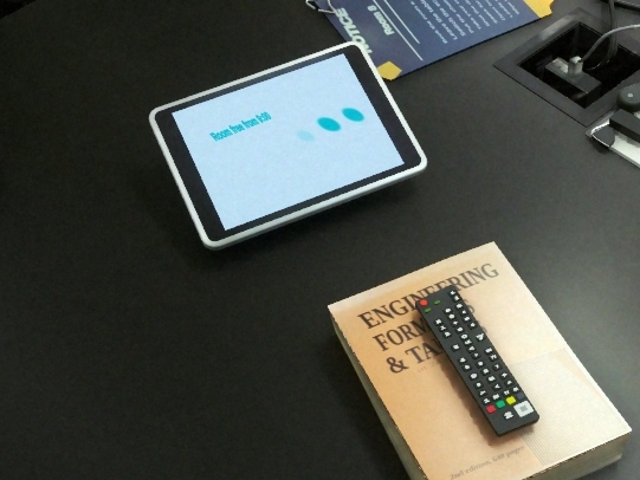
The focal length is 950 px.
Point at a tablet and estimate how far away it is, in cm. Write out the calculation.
Pixel: (247, 146)
Endpoints: (176, 183), (395, 100)
Size in the image = √((395 - 176)² + (183 - 100)²) = 234 px
Physical size ≈ 26.3 cm
Distance from the camera = focal length · physical size / size in the image = 950 · 26.3 / 234 = 106.8 cm
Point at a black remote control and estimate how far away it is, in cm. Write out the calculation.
Pixel: (470, 346)
Endpoints: (456, 374), (495, 349)
Size in the image = √((495 - 456)² + (374 - 349)²) = 46 px
Physical size ≈ 4.4 cm
Distance from the camera = focal length · physical size / size in the image = 950 · 4.4 / 46 = 90.9 cm
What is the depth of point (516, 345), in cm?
89.5
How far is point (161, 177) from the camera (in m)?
1.11
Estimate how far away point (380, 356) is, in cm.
89.5
